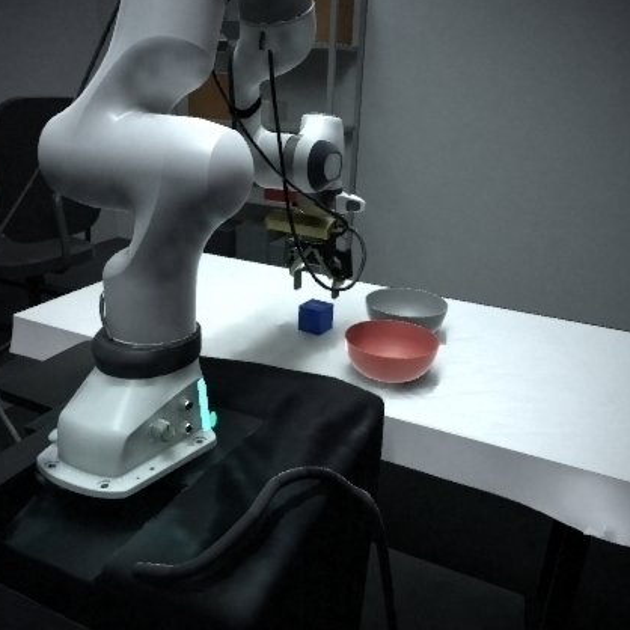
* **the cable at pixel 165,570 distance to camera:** 57cm
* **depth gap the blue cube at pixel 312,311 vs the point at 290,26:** 38cm
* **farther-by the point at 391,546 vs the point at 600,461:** 86cm
